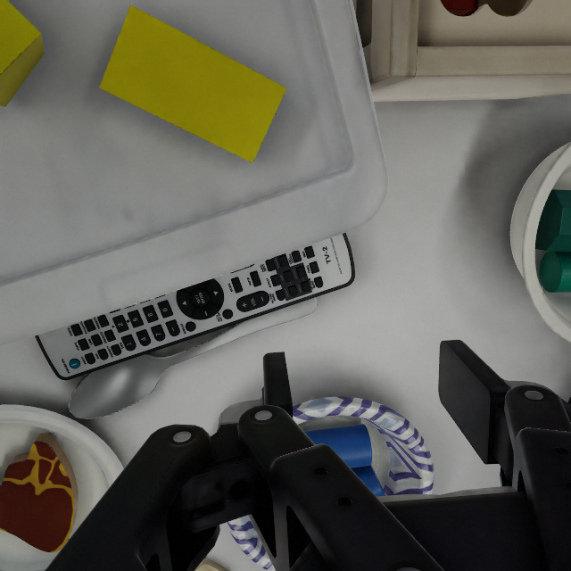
Let me know the depth of the toy steak seen at x=44, y=519. Measure in mm.
Answer:
364 millimetres.
Depth-wise, the yellow block seen at x=192, y=95 or pixel x=384, y=356: which comes first?
Answer:
The yellow block seen at x=192, y=95.
Which is farther out, pixel x=286, y=111 or pixel x=131, y=35?
Answer:
Pixel x=286, y=111.
At what distance from the camera does pixel x=180, y=148 appear? Measure in mm.
Answer:
206 millimetres.
Which is nearer to the camera, would you say: pixel x=122, y=132 or pixel x=322, y=268?
Answer:
Pixel x=122, y=132.
Estimate, in the real 3D scene, the distance from the toy steak seen at x=44, y=519 to the yellow block seen at x=192, y=95. Measure in mm.
Answer:
327 millimetres.
Please give distance of pixel x=393, y=153 from pixel x=322, y=268. Measure in mm.
Answer:
90 millimetres.
